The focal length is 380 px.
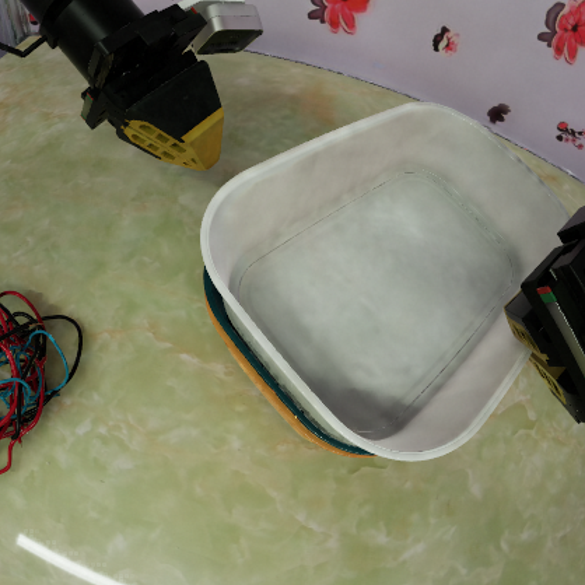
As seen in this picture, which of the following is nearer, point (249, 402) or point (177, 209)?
point (249, 402)

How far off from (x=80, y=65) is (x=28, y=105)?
30.7cm

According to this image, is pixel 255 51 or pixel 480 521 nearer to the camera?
pixel 480 521

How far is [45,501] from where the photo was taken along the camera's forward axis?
0.193 meters

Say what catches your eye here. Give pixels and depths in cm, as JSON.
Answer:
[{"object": "white box", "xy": [402, 214], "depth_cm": 27.4}]

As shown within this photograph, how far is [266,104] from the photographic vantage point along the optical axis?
0.417 metres

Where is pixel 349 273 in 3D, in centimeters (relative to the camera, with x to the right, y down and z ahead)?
(3.6, -1.2, 24.1)

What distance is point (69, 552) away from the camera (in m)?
0.180

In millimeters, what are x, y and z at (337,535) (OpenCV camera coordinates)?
(33, 167, 222)

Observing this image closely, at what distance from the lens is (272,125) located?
39.8 cm

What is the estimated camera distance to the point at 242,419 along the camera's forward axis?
0.250 metres

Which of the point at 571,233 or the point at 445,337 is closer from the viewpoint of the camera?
the point at 571,233

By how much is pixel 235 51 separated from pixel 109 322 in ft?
0.761

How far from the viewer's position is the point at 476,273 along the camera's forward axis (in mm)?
261

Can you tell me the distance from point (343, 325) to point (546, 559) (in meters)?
0.296

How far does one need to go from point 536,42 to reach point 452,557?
618 millimetres

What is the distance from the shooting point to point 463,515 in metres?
0.239

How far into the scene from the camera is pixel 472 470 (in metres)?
0.257
